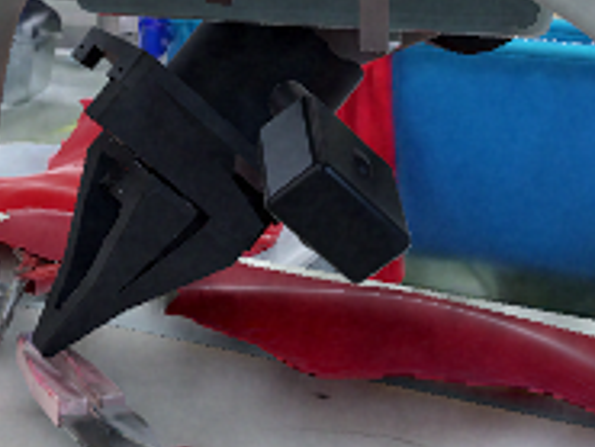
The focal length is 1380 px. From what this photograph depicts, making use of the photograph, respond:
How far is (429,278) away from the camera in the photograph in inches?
67.41

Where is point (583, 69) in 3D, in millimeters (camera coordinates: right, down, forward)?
(303, -165, 1545)

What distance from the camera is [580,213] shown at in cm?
160.5

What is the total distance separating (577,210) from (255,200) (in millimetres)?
1133

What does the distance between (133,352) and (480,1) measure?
189 millimetres

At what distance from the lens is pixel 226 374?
19.70 inches

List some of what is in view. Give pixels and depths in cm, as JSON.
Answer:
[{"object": "pink thread snips", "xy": [94, 397], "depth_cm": 44.5}]

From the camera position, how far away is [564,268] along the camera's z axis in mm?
1640

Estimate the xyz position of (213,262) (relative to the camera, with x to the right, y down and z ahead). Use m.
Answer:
(-0.028, 0.013, 0.467)

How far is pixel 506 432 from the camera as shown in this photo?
0.472 m

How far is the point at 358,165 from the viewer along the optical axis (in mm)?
406

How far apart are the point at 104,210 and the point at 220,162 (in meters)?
0.060

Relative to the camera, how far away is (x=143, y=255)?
18.15 inches

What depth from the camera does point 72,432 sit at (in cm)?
42.5
